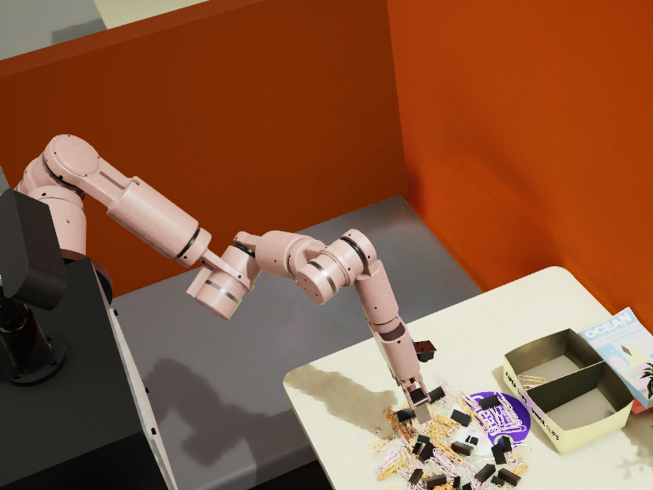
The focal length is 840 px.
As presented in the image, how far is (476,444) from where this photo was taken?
1.361 metres

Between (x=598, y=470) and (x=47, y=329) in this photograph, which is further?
(x=598, y=470)

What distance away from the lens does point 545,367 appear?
4.798 ft

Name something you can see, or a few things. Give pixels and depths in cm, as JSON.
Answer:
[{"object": "pale yellow divided box", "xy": [583, 396], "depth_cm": 140.7}]

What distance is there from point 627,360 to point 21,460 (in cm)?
98.6

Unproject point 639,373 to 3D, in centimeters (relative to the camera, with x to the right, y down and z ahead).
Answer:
(51.1, 21.0, 137.6)

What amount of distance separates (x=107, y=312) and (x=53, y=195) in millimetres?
304

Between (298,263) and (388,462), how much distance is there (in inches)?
15.45

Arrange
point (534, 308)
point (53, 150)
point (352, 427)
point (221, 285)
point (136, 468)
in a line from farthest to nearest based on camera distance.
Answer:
point (534, 308) → point (352, 427) → point (221, 285) → point (53, 150) → point (136, 468)

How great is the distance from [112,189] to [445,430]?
0.660 metres

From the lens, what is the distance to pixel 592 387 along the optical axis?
1.410 metres

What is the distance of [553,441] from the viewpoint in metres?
1.343

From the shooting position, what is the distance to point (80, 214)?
1.212m

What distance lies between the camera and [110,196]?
123.9 centimetres

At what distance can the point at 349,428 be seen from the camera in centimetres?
141.6

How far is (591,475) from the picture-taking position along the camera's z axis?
1.302m

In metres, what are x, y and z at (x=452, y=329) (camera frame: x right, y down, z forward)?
(0.233, 0.156, 1.554)

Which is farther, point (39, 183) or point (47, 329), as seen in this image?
point (39, 183)
